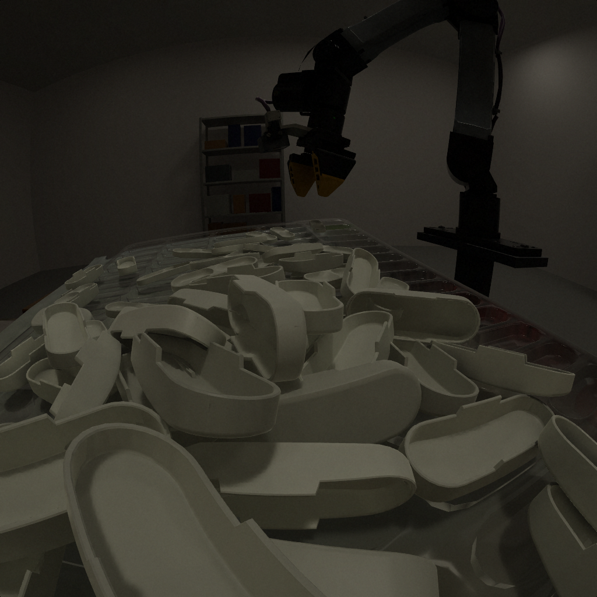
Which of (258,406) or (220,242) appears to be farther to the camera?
(220,242)

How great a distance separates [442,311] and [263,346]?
9.2 centimetres

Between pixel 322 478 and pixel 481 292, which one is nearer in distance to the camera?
pixel 322 478

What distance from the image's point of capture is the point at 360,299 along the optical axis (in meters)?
0.149

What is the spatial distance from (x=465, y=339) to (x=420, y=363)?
0.028 m

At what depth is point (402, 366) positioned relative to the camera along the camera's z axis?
79 millimetres

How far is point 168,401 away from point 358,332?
99mm

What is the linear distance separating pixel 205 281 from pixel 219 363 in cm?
11.3

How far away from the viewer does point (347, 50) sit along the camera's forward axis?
325mm

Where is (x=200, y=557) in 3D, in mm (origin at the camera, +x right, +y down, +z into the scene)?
(-15, 40, 31)

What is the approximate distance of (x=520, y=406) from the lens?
0.083 meters

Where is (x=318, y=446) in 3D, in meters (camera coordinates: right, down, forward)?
(0.005, 0.034, 0.060)

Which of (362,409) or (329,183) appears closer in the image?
(362,409)

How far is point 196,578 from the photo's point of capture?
0.027 meters

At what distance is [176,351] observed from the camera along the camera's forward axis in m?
0.100

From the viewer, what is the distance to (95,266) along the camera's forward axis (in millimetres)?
307

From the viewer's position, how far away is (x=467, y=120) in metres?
0.291
